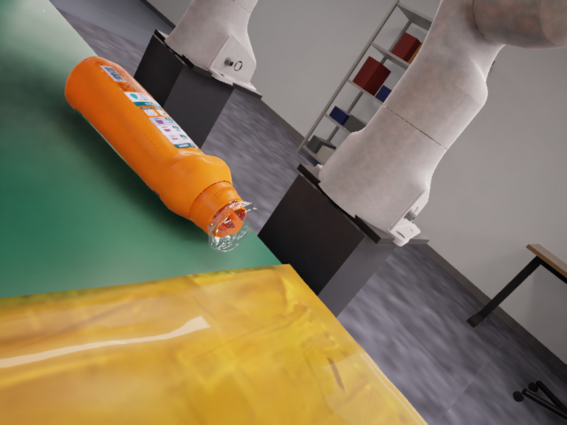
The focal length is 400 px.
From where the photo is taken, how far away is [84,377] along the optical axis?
231 mm

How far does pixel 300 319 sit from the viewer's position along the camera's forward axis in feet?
1.324

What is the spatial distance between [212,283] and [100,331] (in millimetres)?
122

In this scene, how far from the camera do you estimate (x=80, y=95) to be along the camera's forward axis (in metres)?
0.465

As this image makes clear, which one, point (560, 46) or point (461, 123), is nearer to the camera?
point (560, 46)

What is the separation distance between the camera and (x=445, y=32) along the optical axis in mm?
519

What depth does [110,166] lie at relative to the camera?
44.7 cm

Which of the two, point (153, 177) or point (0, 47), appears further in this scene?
point (0, 47)

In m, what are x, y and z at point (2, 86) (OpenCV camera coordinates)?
(-0.319, -0.143, 0.457)

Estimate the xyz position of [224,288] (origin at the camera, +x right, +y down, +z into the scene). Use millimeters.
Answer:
(-55, 71, 376)

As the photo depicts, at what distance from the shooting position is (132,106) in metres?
0.447

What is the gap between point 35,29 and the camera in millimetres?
676

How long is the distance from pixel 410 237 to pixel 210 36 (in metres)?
0.540

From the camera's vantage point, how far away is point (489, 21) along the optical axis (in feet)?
1.572

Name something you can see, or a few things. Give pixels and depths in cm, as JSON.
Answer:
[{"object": "orange bottle", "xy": [91, 85], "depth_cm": 45.9}]

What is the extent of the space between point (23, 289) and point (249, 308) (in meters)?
0.181

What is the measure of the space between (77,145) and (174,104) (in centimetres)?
40.3
